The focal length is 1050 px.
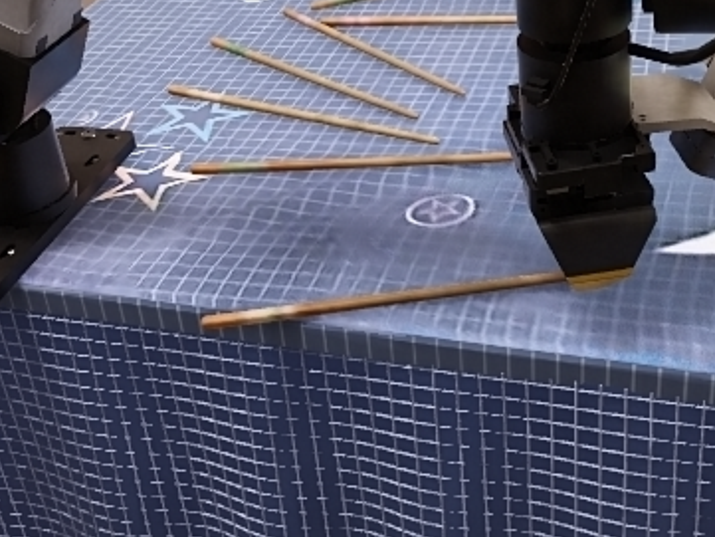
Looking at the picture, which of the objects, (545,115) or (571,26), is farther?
(545,115)

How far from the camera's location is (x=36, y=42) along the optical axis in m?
0.60

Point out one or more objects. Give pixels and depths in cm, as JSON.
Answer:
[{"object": "wooden chopstick", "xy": [313, 308], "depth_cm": 60.3}]

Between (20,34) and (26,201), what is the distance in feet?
0.43

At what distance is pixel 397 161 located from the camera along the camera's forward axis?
72.1 cm

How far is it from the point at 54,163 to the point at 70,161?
0.07m

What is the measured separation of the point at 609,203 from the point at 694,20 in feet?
0.34

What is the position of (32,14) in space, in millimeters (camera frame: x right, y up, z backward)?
(-185, 144, -589)

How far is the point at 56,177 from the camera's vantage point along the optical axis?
69.5 centimetres

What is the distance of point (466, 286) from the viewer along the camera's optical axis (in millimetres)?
604

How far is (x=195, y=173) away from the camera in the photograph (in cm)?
74.2

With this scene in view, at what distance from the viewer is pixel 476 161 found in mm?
715

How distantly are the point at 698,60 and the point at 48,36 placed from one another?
14.58 inches

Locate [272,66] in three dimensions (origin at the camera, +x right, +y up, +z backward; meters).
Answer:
(-0.071, 0.169, -0.868)

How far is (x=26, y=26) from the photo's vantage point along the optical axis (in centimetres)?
59.3

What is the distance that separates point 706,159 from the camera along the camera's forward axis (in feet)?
1.74
